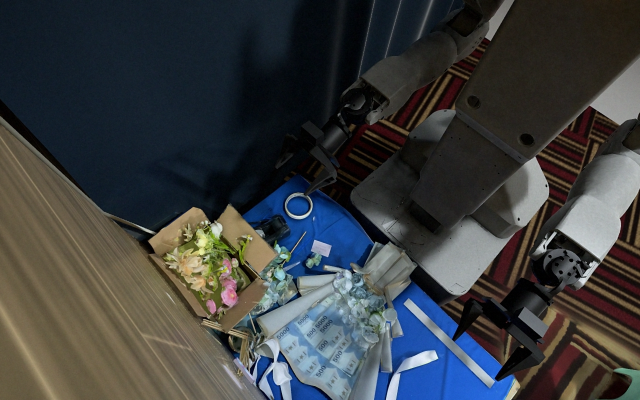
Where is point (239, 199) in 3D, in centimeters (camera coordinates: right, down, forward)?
(-29.3, -0.3, 132.1)

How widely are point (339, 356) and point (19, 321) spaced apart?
89.7 centimetres

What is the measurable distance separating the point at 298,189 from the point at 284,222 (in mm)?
178

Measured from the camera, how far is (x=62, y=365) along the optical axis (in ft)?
0.608

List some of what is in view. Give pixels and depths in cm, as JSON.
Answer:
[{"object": "white satin ribbon strip", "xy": [423, 359], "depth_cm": 100.3}, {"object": "long grey ribbon", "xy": [472, 364], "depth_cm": 100.8}, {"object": "money bouquet", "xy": [331, 323], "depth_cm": 100.4}]

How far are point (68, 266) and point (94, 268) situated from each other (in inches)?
2.96

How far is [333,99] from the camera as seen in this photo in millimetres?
1490

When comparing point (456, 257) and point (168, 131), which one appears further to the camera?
point (456, 257)

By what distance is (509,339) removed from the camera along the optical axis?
4.371 feet

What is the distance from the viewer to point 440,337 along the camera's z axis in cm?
103.5

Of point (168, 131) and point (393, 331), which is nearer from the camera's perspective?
point (168, 131)

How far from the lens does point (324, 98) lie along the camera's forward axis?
1375 millimetres

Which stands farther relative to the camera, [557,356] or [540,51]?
[557,356]

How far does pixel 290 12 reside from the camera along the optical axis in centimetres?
92.3

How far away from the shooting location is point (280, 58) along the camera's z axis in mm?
1008

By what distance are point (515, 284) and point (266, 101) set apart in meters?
1.178

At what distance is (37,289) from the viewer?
0.738 ft

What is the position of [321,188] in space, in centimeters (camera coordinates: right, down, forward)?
(0.8, -5.1, 156.5)
